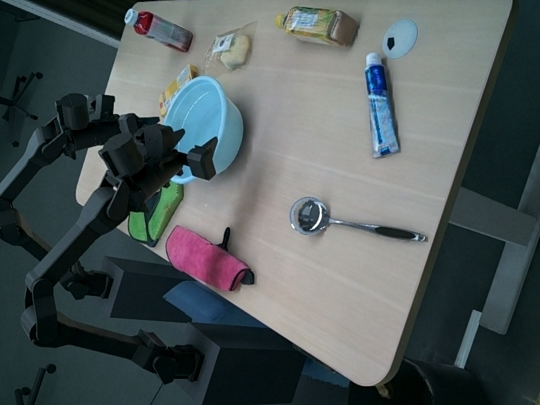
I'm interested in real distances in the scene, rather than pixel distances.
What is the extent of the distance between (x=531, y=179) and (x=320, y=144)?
66.7 cm

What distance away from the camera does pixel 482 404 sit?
1.450m

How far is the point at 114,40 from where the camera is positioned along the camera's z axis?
2.049 m

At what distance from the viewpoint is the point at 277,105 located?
1272mm

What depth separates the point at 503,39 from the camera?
0.905 meters

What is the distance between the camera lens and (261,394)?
4.504 ft

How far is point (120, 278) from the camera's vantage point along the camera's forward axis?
163.8 centimetres

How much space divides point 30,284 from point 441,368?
3.215 ft

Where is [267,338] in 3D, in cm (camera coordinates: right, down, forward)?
(-0.6, 33.9, 143.3)

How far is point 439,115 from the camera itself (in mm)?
957

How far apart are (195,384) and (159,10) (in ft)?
3.728

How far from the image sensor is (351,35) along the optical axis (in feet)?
3.708

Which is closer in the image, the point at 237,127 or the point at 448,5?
the point at 448,5

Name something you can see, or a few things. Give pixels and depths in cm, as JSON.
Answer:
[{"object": "yellow bottle", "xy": [329, 31], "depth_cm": 110.8}, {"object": "red juice bottle", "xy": [169, 31], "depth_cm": 154.9}, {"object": "pink cloth", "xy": [188, 255], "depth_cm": 136.9}, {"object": "metal ladle", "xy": [303, 218], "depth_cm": 110.3}, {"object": "white round disc", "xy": [407, 31], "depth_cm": 104.0}]

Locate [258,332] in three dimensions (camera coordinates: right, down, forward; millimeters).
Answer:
(-29, 330, 1455)

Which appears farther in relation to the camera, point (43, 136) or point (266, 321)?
point (43, 136)

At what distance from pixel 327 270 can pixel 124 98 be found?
1.066 metres

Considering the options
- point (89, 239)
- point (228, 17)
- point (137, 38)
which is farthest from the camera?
point (137, 38)
